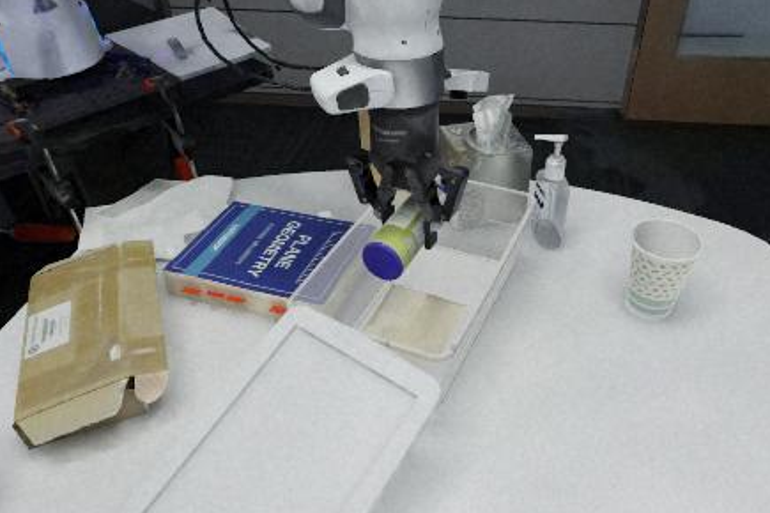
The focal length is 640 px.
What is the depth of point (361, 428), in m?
0.602
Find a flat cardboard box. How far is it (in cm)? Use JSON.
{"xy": [64, 368], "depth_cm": 70.5}
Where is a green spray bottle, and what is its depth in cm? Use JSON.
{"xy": [406, 237], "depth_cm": 69.3}
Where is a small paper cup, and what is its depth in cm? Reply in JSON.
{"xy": [662, 248], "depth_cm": 84.7}
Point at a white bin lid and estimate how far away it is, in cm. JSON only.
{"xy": [340, 411], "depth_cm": 61.5}
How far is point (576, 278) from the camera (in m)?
0.909
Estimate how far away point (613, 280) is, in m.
0.906
